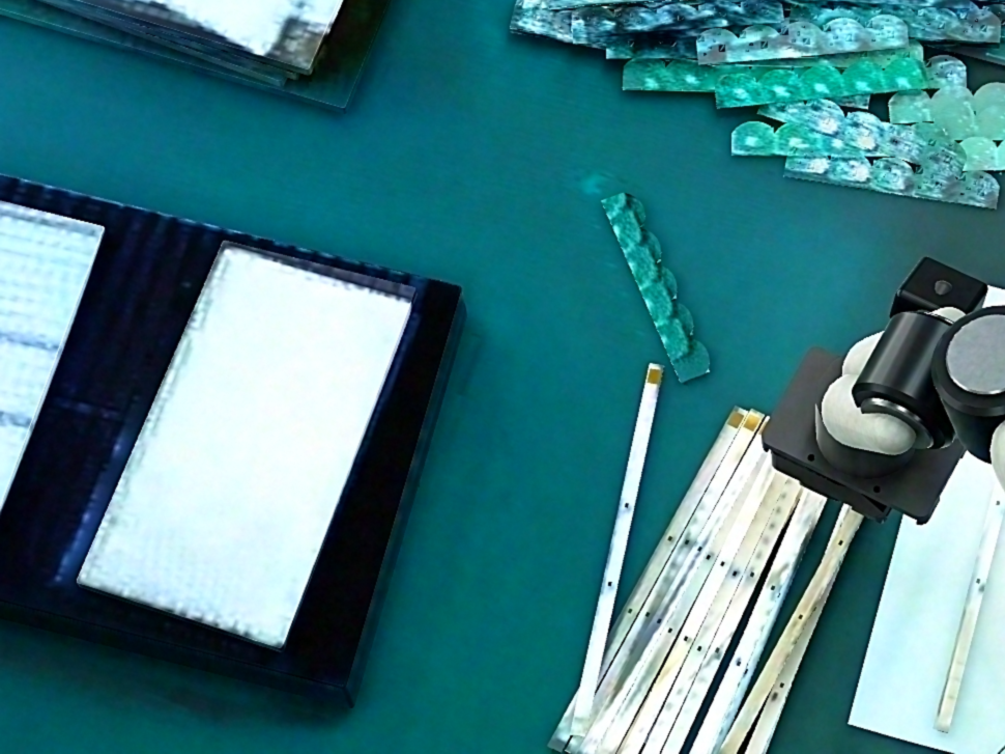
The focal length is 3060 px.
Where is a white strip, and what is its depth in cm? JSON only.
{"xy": [740, 731], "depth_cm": 170.1}
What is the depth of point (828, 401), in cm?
160.8
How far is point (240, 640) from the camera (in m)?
1.741
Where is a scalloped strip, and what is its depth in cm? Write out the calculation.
Location: (833, 39)
Edge pixels: (697, 47), (907, 30)
Size in pixels = √((907 − 697)² + (47 − 30)²) = 211 px
True size ≈ 13.3 cm
Depth = focal length × true size / size in pixels = 3060 × 13.3 / 211 = 192.9 cm
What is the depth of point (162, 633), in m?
1.745
